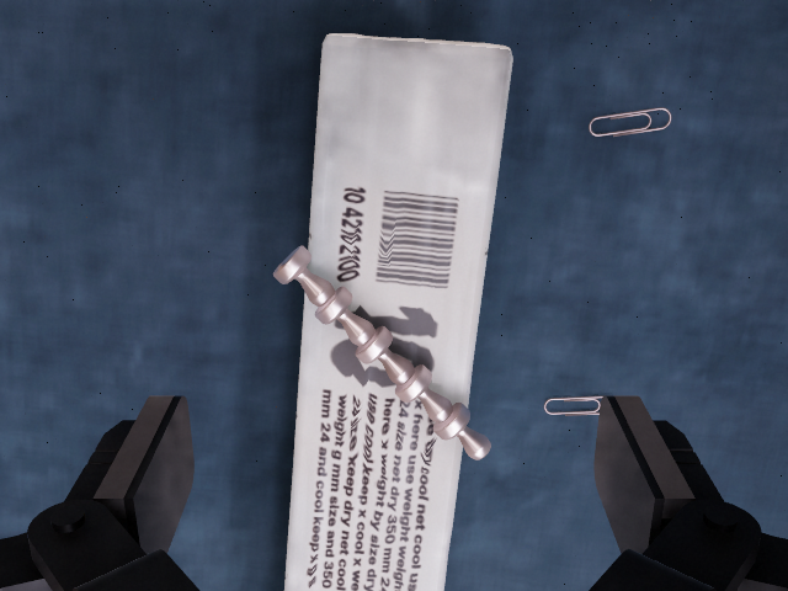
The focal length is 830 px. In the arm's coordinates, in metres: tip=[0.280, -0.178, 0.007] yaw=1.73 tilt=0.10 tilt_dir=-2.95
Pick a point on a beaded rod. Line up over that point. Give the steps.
Beaded rod: at (454, 415)
Spot straight below the gripper: (394, 333)
Error right in the picture ≈ 0.017 m
Error up in the picture ≈ -0.022 m
Picture right, in the arm's axes = (cos(yaw), sin(yaw)) = (cos(1.73), sin(1.73)) = (-0.159, 0.987)
Picture up, in the arm's axes = (-sin(yaw), cos(yaw)) = (-0.987, -0.159)
Move = error right × picture right + error up × picture up = 0.017 × (-0.159, 0.987) + (-0.022) × (-0.987, -0.159) = (0.019, 0.020) m
Target = tip + move = (0.280, -0.178) + (0.019, 0.020) = (0.299, -0.158) m
Distance to move = √(0.019² + 0.020²) = 0.028 m
Lined up to begin with (within 0.02 m)? 0.028 ≥ 0.02, so no
